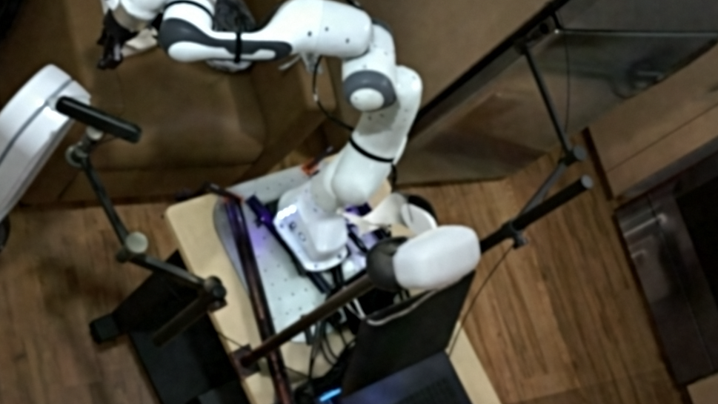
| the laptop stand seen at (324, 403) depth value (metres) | 2.71 |
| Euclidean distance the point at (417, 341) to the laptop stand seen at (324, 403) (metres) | 0.27 |
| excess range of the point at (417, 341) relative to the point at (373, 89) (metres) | 0.44 |
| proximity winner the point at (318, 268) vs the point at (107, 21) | point at (107, 21) |
